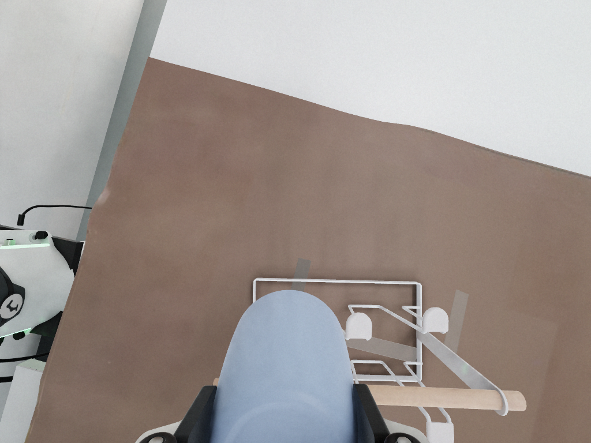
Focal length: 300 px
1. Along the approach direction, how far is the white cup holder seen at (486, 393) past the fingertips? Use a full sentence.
The forward distance from the fingertips along the gripper's pointing direction to the white cup holder seen at (486, 393) is 10.3 cm.
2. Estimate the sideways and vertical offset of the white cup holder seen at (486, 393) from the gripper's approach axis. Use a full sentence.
The sideways and vertical offset from the gripper's axis to the white cup holder seen at (486, 393) is 15.9 cm right and 5.1 cm down.
